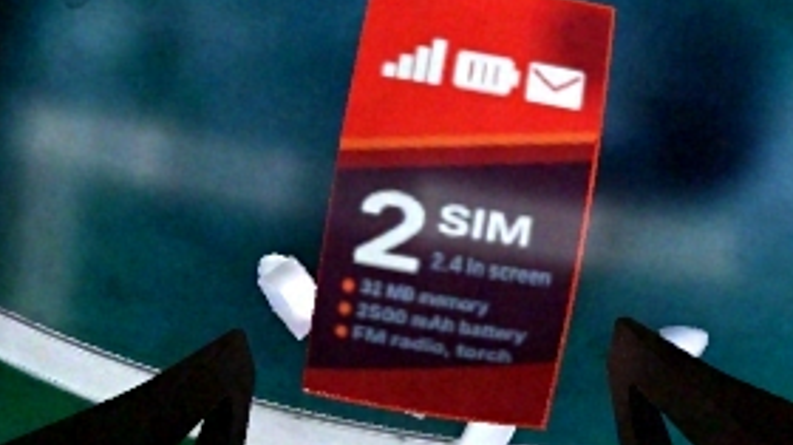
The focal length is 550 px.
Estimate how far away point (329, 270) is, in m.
0.163
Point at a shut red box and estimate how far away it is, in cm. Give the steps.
Pixel: (460, 114)
Edge pixels: (334, 178), (588, 220)
Size in pixels = √((588 - 334)² + (220 - 178)²) = 257 px
Physical size ≈ 8.0 cm
Distance = focal length · physical size / size in pixels = 550 · 8.0 / 257 = 17.1 cm
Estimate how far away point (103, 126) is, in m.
0.322
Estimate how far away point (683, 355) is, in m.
0.081
